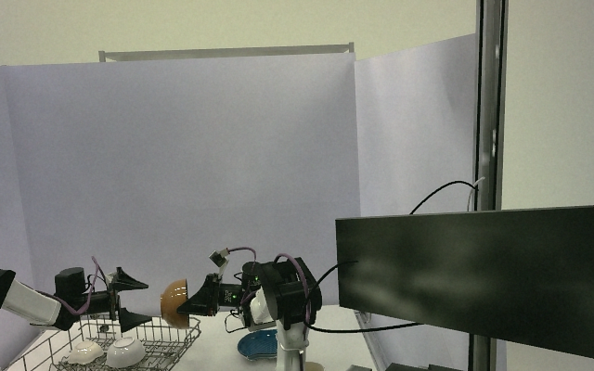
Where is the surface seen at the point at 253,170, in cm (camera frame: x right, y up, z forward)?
(-15.5, 5.5, 166.4)

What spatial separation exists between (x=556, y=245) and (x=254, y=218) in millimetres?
1262

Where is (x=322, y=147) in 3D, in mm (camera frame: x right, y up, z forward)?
(91, 134, 1661)

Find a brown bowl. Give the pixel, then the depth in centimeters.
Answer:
[173,291], 117.0 centimeters

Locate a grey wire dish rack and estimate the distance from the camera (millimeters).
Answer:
[165, 353], 1429 millimeters

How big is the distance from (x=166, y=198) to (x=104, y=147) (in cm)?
27.7

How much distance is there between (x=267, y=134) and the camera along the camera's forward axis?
164.3 centimetres

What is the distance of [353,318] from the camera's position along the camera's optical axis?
1.641 meters

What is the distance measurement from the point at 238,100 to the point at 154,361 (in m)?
0.883

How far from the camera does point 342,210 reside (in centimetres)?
170.7

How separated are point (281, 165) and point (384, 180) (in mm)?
458

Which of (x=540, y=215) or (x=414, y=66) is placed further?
(x=414, y=66)

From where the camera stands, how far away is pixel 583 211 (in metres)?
0.501

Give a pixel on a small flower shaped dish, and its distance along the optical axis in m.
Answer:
[80,351], 1.400 m

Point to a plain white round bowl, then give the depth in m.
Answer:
(118, 357), 1.362 m

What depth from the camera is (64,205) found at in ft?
5.434

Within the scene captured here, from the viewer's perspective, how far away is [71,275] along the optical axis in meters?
1.149

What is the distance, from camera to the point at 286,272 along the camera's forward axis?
0.914 meters

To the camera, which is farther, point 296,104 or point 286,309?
point 296,104

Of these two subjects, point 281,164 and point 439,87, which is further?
point 281,164

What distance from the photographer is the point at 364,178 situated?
1601 millimetres
